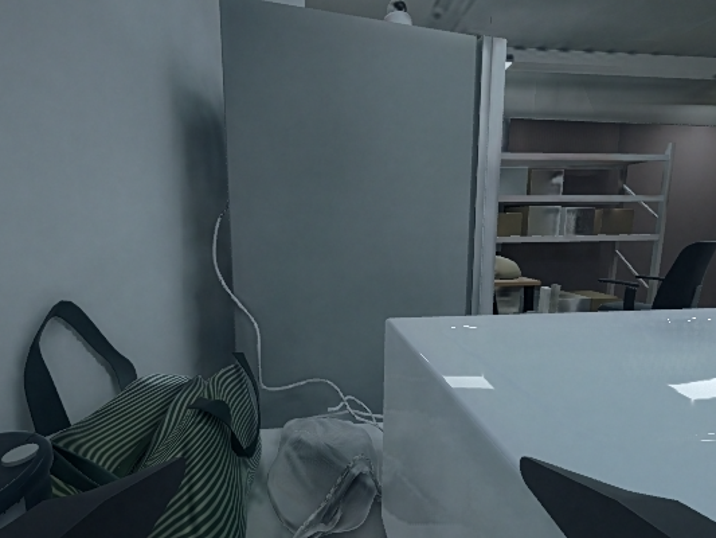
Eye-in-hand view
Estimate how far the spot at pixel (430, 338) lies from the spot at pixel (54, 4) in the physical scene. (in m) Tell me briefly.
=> ~0.521 m
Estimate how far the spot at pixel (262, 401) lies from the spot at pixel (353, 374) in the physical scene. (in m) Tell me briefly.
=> ~0.187 m
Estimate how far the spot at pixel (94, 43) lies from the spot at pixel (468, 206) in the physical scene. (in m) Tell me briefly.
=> ~0.660 m
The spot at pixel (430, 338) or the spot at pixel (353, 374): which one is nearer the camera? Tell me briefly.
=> Going with the spot at pixel (430, 338).
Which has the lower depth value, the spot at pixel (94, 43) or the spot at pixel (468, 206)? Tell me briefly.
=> The spot at pixel (94, 43), it seems.
